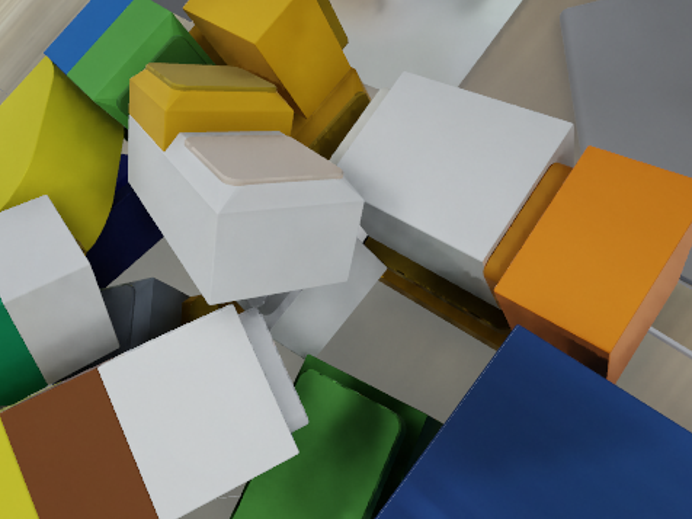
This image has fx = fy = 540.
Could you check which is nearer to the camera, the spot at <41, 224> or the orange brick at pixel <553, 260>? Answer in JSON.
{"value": "orange brick at pixel <553, 260>"}

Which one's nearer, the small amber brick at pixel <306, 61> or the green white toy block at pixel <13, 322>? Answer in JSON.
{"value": "green white toy block"}

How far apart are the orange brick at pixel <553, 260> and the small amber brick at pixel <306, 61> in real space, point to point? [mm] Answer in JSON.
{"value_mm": 77}

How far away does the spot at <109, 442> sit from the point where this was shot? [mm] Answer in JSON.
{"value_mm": 101}

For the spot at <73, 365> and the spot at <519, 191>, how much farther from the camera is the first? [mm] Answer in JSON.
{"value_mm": 26}

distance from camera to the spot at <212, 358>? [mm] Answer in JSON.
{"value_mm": 107}

